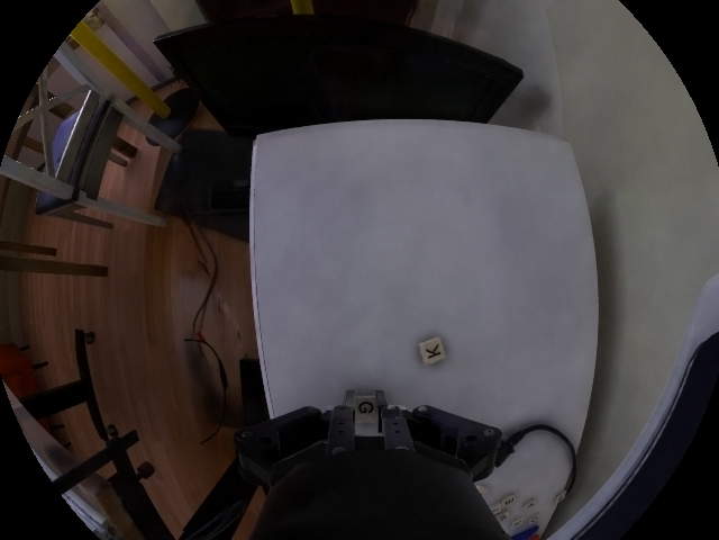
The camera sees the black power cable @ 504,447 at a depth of 18 cm.
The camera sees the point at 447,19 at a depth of 58 cm.
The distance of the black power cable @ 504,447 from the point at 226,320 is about 88 cm.
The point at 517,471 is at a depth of 19 cm.
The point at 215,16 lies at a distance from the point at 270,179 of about 114 cm.
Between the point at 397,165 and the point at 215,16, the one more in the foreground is the point at 397,165.
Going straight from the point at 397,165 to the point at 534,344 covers 21 cm.
